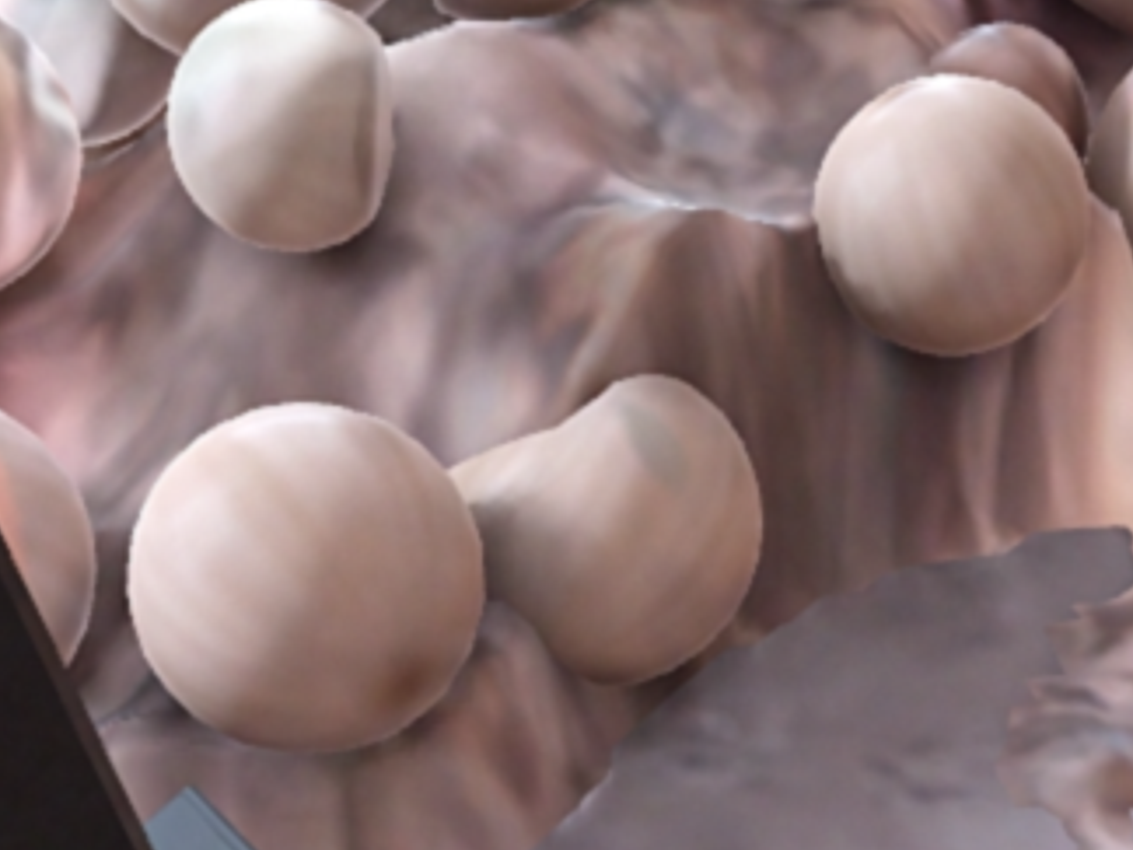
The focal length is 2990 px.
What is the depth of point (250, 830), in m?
0.557
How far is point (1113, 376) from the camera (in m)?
0.676
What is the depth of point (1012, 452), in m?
0.671
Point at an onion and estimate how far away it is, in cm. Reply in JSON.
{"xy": [302, 68], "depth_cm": 56.8}
